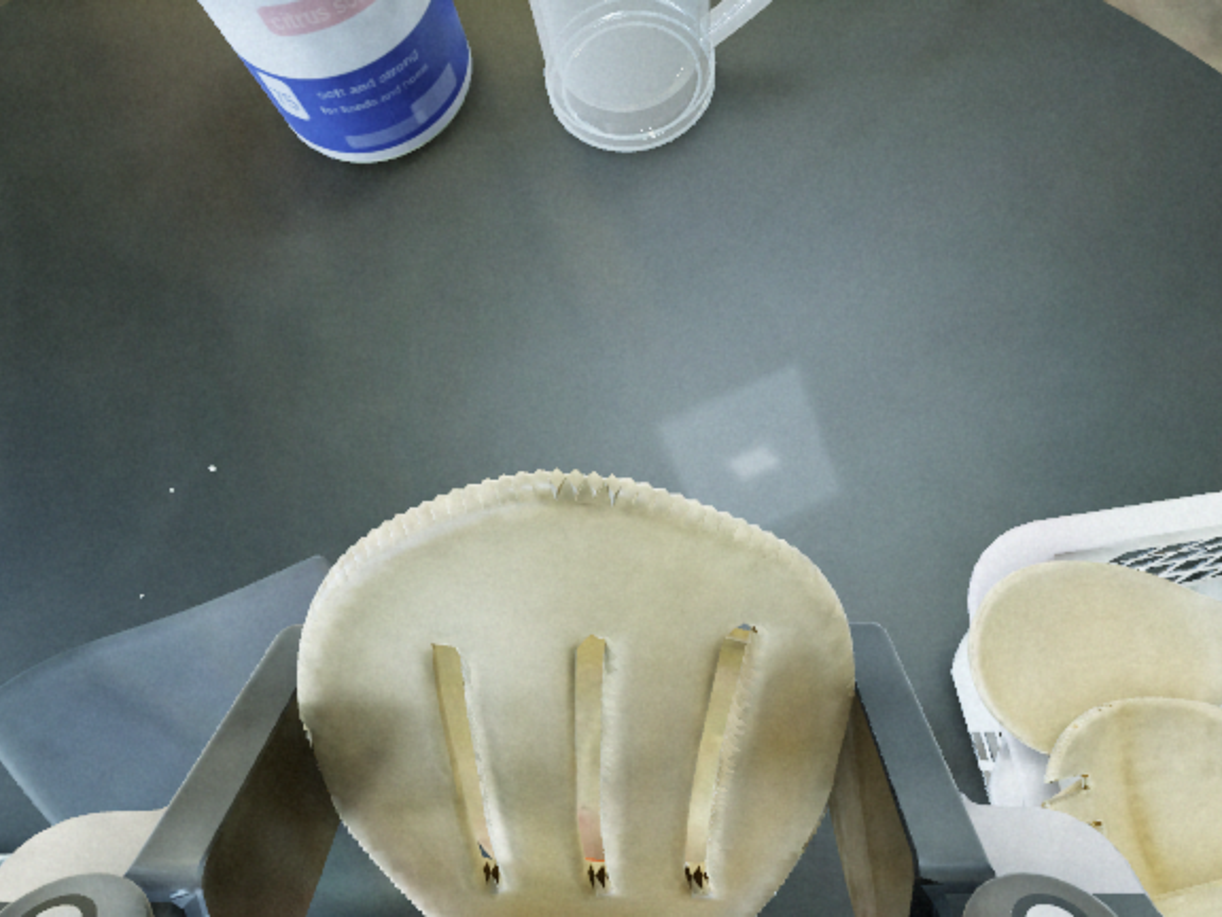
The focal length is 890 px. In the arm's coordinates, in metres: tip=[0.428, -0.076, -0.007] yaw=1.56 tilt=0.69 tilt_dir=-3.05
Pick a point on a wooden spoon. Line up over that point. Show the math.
Wooden spoon: at (1142, 623)
Where the gripper would land: (626, 682)
Offset right in the picture: about 0.149 m
Offset up in the picture: about 0.023 m
Picture right, in the arm's axes = (cos(yaw), sin(yaw)) = (cos(1.56), sin(1.56)) = (0.011, 1.000)
Picture up, in the arm's axes = (-sin(yaw), cos(yaw)) = (-1.000, 0.011)
Move = offset right * picture right + offset up * picture up = 0.149 * (0.011, 1.000) + 0.023 * (-1.000, 0.011) = (-0.021, 0.149) m
New position = tip + move = (0.428, -0.076) + (-0.021, 0.149) = (0.407, 0.073) m
Length of the move = sqrt((-0.021)^2 + 0.149^2) = 0.150 m
Lined up before the move (within 0.02 m)? 0.150 >= 0.02, so no
